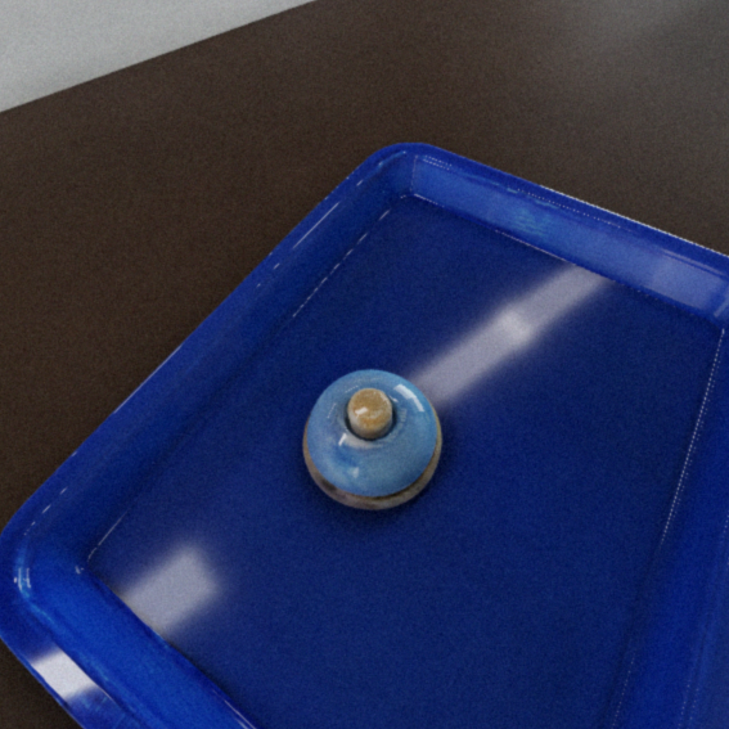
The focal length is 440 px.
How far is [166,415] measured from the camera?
0.713 feet

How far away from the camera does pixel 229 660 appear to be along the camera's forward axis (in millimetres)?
180

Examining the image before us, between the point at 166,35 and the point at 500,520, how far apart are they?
52.3cm

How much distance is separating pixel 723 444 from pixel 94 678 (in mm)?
275

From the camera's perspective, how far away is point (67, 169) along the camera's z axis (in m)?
0.336

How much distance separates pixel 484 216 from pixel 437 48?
0.228 meters

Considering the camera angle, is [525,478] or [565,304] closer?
[525,478]

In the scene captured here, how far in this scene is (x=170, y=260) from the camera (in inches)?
11.34

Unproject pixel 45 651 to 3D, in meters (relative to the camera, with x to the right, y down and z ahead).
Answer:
(-0.114, 0.103, 0.164)

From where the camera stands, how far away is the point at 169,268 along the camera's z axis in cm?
28.5

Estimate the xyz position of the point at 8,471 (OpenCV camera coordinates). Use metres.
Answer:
(-0.176, 0.053, 0.224)

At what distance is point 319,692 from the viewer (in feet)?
0.570

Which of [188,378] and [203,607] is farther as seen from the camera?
[188,378]

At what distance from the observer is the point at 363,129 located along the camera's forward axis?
1.144 ft

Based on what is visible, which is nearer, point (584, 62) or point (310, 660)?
point (310, 660)

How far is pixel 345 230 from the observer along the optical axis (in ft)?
0.913

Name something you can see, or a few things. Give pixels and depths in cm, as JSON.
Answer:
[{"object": "light blue domed disc", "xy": [350, 436], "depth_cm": 18.5}]

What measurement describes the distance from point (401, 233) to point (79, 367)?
208mm
